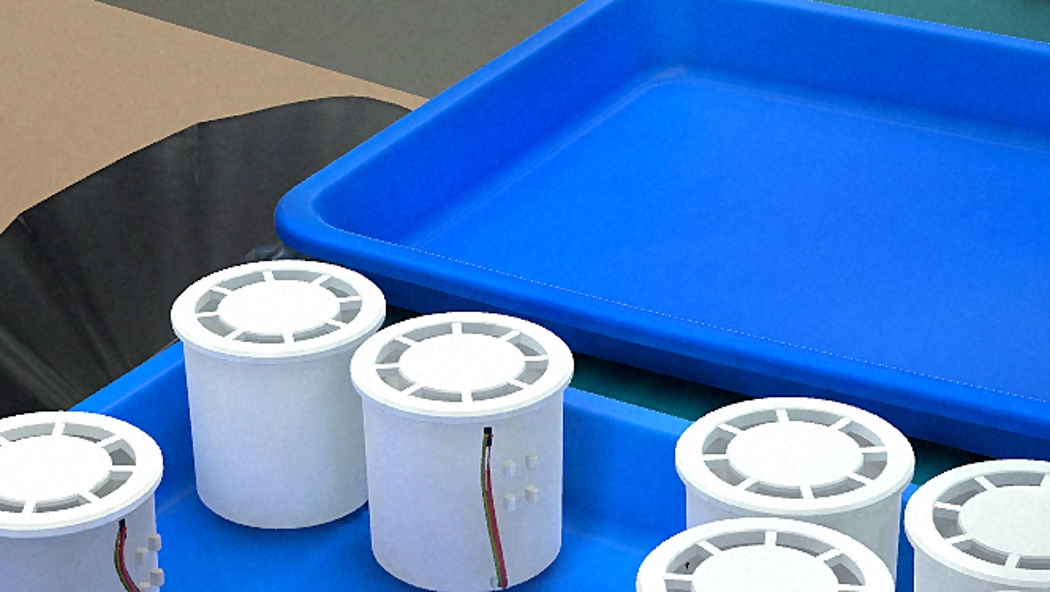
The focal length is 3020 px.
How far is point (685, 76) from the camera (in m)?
1.090
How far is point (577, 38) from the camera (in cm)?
106.2
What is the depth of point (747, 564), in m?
0.679
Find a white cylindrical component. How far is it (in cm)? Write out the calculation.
Location: (266, 450)
Endpoints: (278, 261), (278, 528)
Span in pixels = 528 − 261 = 267 px
Physical span ≈ 7.4 cm
Depth = focal length × physical span ÷ span in pixels = 3020 × 7.4 ÷ 267 = 83.7 cm
